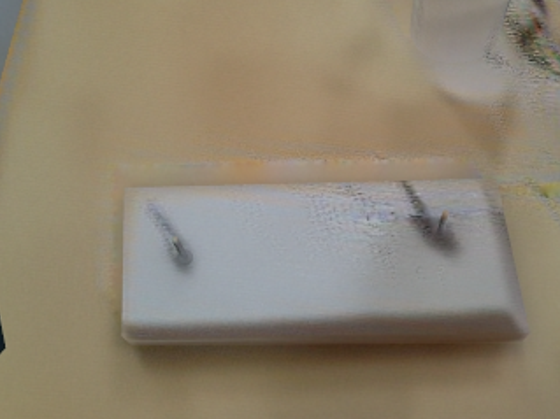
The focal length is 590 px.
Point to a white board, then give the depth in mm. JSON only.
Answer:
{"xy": [397, 255], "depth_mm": 324}

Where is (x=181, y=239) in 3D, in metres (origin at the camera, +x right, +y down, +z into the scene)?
(-0.056, 0.017, 0.346)

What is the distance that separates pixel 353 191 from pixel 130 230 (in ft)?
0.435

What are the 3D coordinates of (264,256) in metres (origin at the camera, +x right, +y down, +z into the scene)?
(-0.009, 0.027, 0.334)

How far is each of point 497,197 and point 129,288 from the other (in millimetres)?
214

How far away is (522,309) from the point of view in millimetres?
300

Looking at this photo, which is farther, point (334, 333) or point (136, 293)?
point (136, 293)

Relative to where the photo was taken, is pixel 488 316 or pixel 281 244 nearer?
pixel 488 316

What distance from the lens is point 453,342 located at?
1.023 ft

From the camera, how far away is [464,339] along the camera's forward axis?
30.6 centimetres

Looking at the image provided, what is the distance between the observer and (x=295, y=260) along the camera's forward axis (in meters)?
0.331

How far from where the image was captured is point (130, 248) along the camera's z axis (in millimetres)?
348

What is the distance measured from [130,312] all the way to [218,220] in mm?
70

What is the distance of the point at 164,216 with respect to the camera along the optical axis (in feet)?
1.166

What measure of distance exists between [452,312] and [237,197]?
139 millimetres

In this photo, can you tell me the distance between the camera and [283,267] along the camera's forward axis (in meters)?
0.329

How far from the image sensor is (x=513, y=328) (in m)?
0.296

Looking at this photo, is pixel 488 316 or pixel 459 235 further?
pixel 459 235
